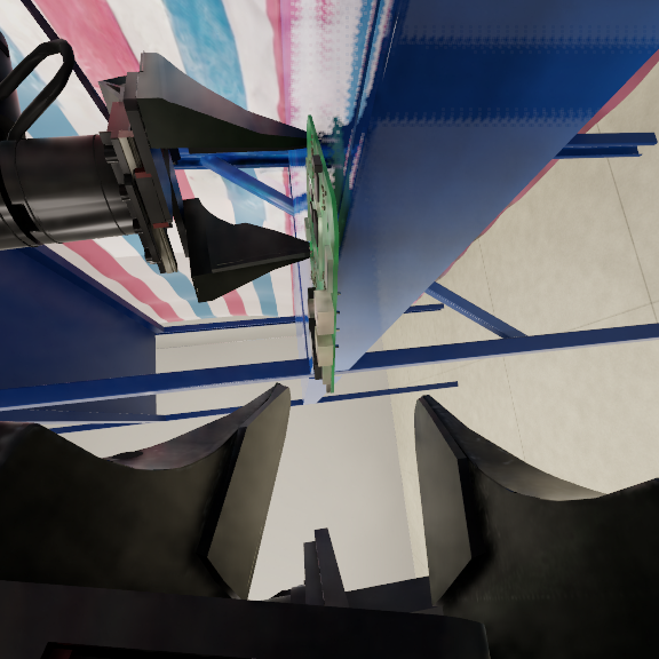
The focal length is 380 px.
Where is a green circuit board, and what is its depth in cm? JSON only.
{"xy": [318, 177], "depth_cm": 15.6}
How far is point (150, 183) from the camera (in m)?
0.193
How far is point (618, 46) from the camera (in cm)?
7.5
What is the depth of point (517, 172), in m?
0.113
